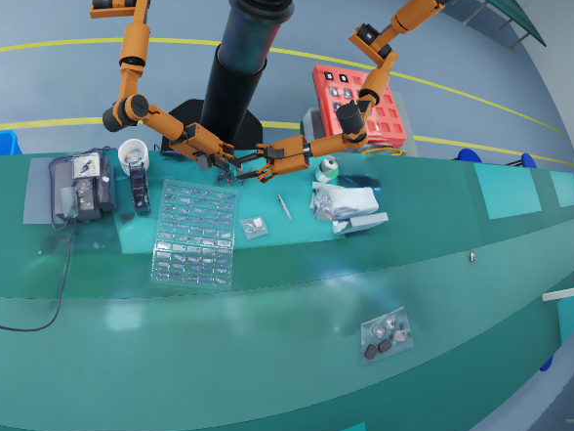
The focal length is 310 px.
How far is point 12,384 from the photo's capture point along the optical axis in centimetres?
55.8

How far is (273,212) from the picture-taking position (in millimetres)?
982

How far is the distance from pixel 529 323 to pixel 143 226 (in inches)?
75.36

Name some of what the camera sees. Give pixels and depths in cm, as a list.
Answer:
- grey mat [32, 204]: 71.8 cm
- white round can [131, 146]: 82.5 cm
- soldering station [83, 204]: 70.3 cm

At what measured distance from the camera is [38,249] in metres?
0.70

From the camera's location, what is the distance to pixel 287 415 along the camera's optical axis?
81.5 centimetres

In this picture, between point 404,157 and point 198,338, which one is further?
point 404,157

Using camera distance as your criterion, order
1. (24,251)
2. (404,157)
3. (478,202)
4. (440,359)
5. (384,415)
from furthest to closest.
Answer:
(478,202), (404,157), (440,359), (384,415), (24,251)

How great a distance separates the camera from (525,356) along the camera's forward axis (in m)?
1.23

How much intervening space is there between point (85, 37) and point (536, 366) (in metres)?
3.62

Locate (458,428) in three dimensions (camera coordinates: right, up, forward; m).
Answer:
(0.715, -0.939, 0.984)

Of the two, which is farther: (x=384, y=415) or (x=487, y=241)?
(x=487, y=241)

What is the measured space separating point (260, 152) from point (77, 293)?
64.8 centimetres

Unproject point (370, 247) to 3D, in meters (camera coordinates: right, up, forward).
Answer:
(0.294, -0.116, 1.070)

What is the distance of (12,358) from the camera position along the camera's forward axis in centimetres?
58.3

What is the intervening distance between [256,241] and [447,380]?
37.57 inches

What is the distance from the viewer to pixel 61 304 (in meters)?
0.69

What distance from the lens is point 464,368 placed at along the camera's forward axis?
1.07m
